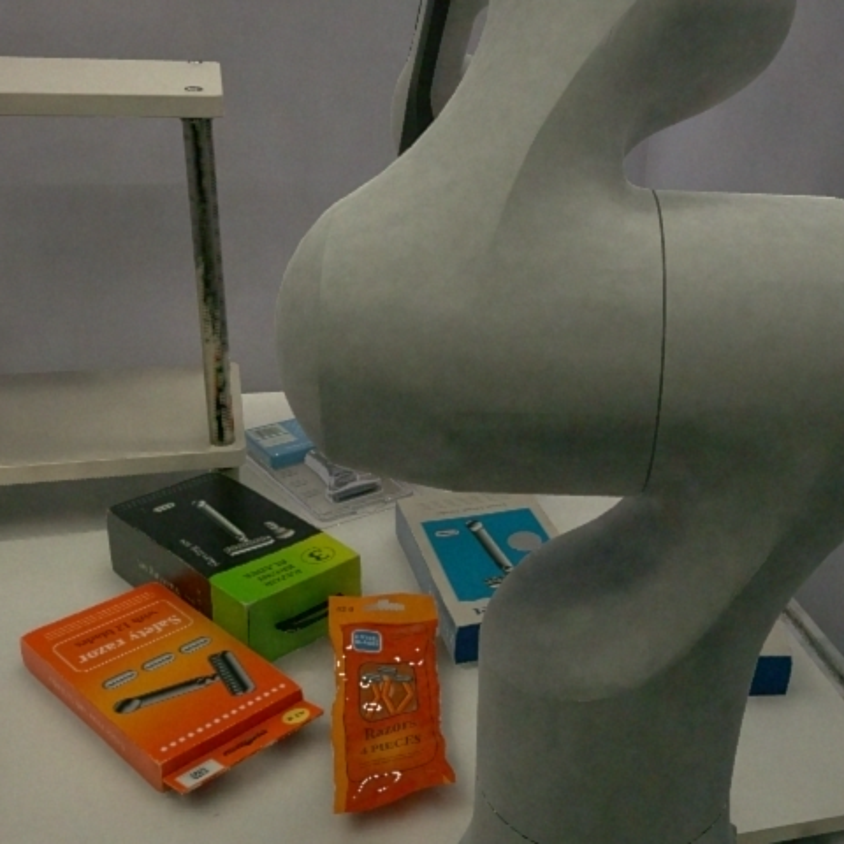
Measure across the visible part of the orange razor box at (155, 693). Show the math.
Actual size ≈ 10.8 cm
Opposite edges: (107, 745), (218, 626)
Size in pixels = √((218 - 107)² + (745 - 626)²) = 163 px
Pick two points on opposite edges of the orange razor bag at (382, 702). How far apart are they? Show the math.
Actual size ≈ 6.9 cm
Opposite edges: (332, 705), (440, 699)
Size in pixels = √((440 - 332)² + (705 - 699)²) = 108 px
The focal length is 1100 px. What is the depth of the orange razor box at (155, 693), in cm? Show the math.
Depth = focal length · actual size / size in pixels = 1100 · 10.8 / 163 = 72.9 cm
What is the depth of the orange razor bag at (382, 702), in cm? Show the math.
Depth = focal length · actual size / size in pixels = 1100 · 6.9 / 108 = 70.3 cm
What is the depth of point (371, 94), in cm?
111.0
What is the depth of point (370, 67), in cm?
110.0
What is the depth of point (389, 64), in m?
1.103
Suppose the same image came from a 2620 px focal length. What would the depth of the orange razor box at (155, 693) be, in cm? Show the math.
Depth = focal length · actual size / size in pixels = 2620 · 10.8 / 163 = 173.6 cm
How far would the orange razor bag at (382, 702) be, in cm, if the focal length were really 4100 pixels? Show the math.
Depth = focal length · actual size / size in pixels = 4100 · 6.9 / 108 = 261.9 cm
